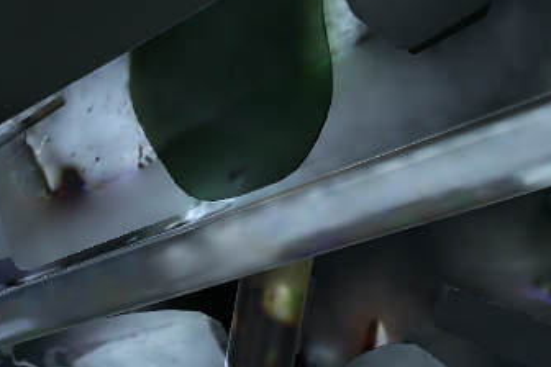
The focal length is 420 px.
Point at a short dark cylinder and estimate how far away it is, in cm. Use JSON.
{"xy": [263, 330], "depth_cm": 13.3}
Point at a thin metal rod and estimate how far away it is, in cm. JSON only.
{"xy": [46, 108], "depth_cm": 24.1}
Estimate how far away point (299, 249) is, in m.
0.080
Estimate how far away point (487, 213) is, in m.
0.175
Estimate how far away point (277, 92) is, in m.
0.200
